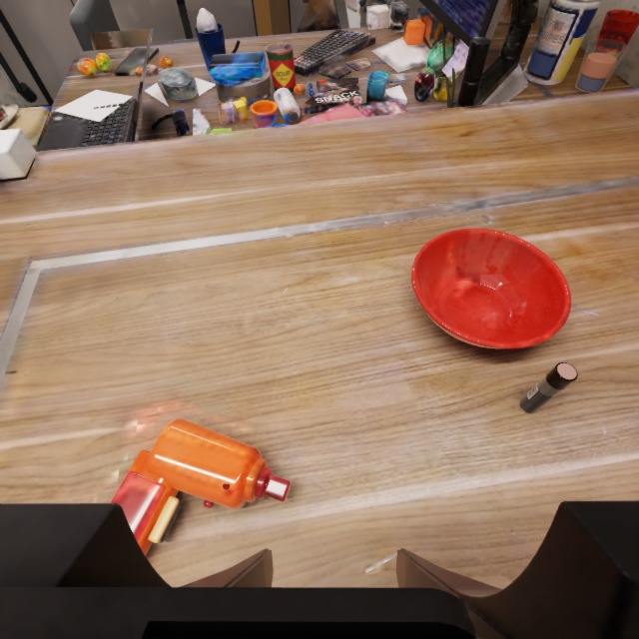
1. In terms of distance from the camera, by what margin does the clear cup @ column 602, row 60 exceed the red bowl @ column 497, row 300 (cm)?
44.7
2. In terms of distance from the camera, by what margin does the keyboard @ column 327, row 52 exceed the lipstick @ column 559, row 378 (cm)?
74.5
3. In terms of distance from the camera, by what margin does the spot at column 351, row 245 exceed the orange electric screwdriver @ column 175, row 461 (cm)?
20.1
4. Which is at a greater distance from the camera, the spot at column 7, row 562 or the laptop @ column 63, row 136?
laptop @ column 63, row 136
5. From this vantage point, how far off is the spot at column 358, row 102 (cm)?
94.5
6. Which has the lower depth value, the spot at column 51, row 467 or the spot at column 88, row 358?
spot at column 51, row 467
